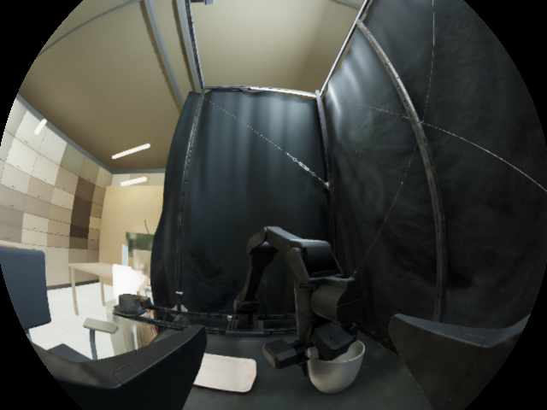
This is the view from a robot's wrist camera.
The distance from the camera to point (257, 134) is 1.028m.
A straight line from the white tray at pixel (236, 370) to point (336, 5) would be 2.183m long.
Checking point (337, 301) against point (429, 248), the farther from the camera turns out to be point (429, 248).
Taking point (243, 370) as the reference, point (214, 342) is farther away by 0.150m.
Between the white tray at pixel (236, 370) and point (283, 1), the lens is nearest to the white tray at pixel (236, 370).
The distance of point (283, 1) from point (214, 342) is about 2.119m.
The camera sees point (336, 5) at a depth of 0.887m.
